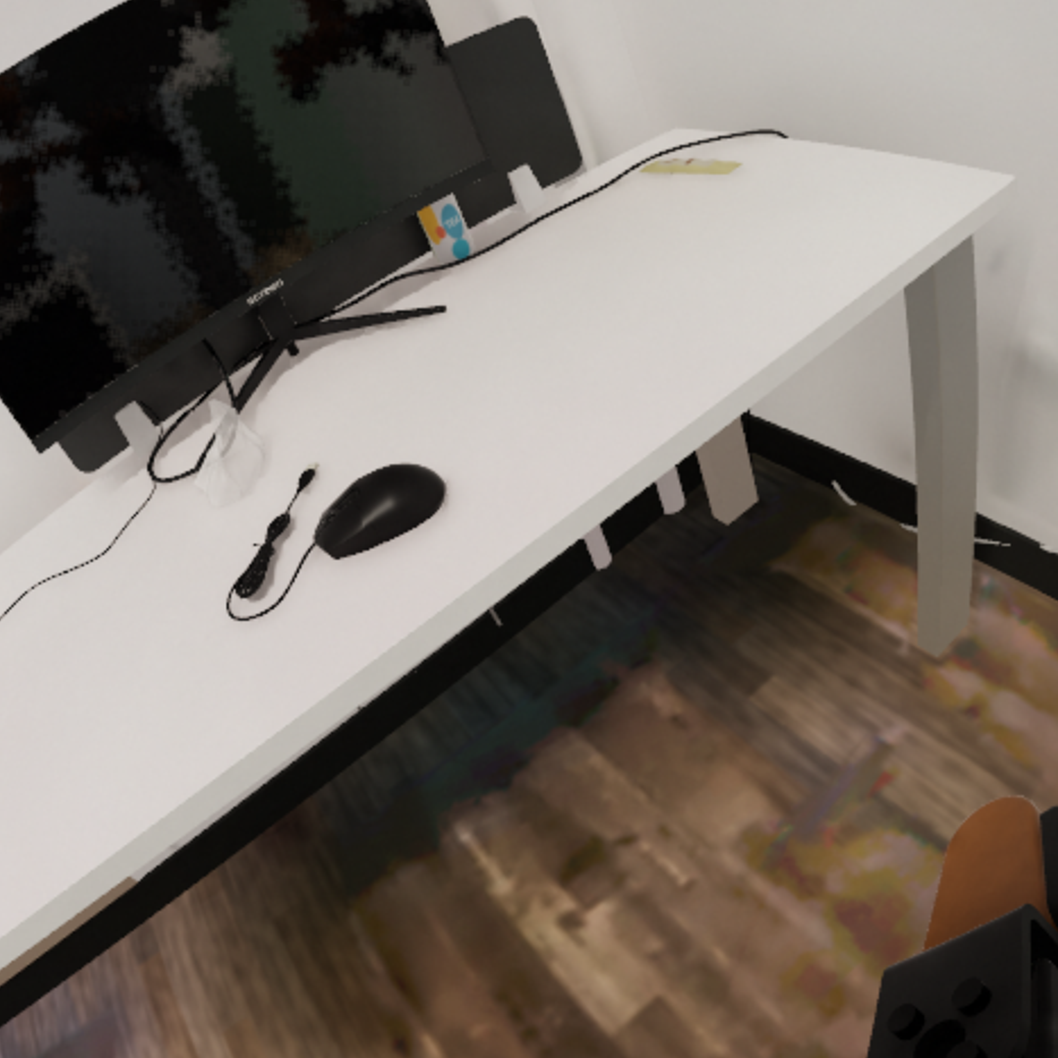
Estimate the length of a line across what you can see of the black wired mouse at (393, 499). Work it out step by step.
Real span: about 11.4 cm
Edge pixels: (312, 537), (441, 478)
Span in the image = sqrt((441 - 312)^2 + (537 - 478)^2) = 142 px
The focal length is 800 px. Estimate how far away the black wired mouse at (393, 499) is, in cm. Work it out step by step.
Distance from the camera = focal length * real span / span in the image = 800 * 11.4 / 142 = 64.2 cm
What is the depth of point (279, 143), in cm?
76.2
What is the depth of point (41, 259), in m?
0.67
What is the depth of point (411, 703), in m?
1.45
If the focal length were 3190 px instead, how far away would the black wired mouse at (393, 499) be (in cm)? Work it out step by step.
Distance from the camera = focal length * real span / span in the image = 3190 * 11.4 / 142 = 256.1 cm
